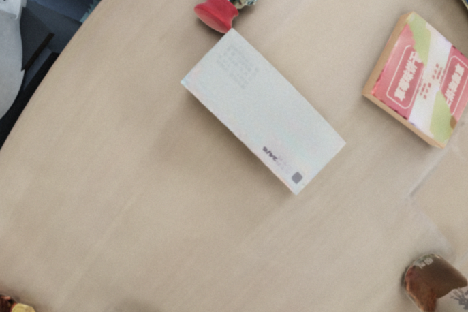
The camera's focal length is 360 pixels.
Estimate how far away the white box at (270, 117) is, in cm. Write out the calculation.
Physical size ≈ 12.6 cm
Edges: (205, 54), (322, 168)
Size in pixels = √((322 − 205)² + (168 − 54)²) = 163 px
Distance from the camera = focal length × physical size ÷ size in pixels = 360 × 12.6 ÷ 163 = 27.8 cm
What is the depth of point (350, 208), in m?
0.347
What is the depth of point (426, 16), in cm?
29.7
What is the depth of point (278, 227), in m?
0.352
